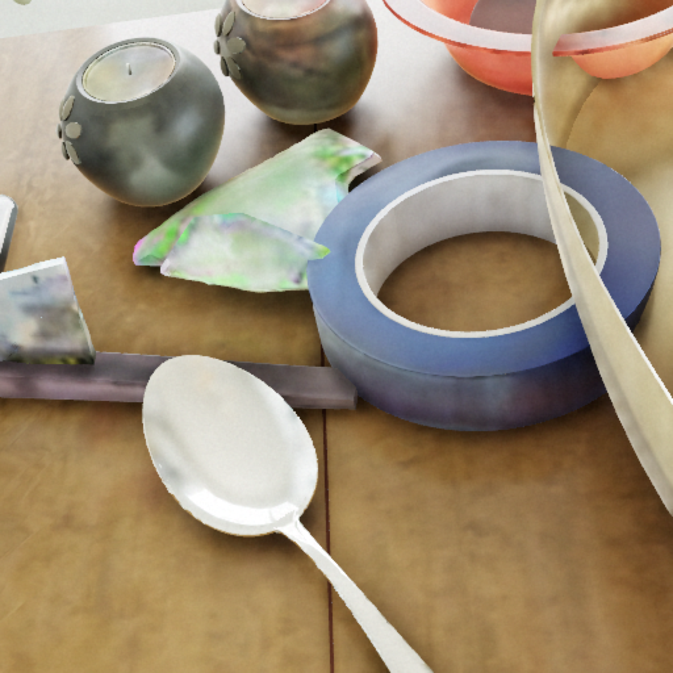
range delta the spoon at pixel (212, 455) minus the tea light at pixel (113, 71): -8 centimetres.
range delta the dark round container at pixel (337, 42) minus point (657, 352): 11 centimetres.
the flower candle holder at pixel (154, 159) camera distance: 46 centimetres.
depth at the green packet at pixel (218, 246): 43 centimetres.
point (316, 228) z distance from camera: 45 centimetres.
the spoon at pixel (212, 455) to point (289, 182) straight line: 12 centimetres.
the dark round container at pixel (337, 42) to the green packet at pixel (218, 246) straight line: 11 centimetres.
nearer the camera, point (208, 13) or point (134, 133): Point (134, 133).
